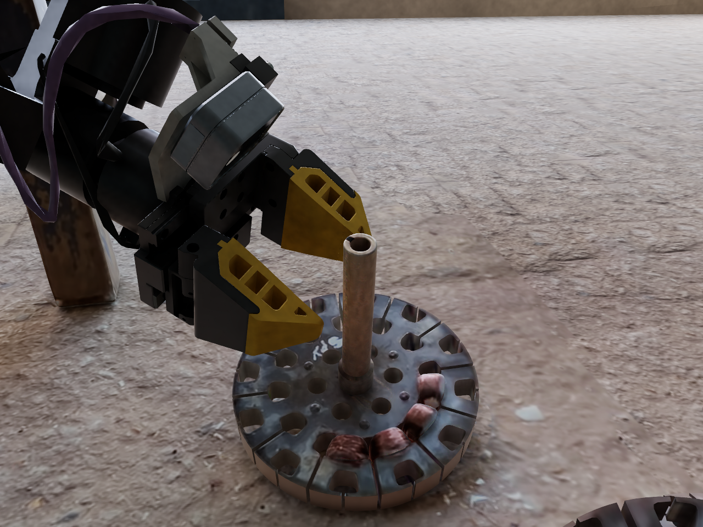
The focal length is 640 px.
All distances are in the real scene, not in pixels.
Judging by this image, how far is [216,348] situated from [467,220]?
0.32 meters

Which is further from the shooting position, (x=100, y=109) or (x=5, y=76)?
(x=100, y=109)

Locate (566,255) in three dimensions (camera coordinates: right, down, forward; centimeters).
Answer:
(19.9, -0.7, 59.4)

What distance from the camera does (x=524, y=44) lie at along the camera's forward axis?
1796mm

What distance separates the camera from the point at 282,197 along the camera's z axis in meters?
0.36

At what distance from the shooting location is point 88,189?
0.35 m

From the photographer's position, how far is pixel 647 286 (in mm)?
543

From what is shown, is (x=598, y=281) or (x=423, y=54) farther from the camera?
(x=423, y=54)

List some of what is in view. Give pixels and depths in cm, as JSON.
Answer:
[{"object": "grey stator", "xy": [386, 383], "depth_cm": 36.3}]

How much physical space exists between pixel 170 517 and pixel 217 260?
133 millimetres

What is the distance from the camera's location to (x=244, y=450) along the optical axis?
363 millimetres

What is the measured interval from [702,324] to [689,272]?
0.09m

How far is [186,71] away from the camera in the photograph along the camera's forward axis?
1370mm

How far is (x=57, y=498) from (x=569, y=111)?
100.0 centimetres

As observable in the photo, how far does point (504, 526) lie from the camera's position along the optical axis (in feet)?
1.04

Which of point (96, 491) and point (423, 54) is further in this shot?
point (423, 54)

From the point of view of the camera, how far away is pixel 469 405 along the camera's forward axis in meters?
0.35

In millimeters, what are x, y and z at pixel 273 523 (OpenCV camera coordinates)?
(-39, 129, 317)
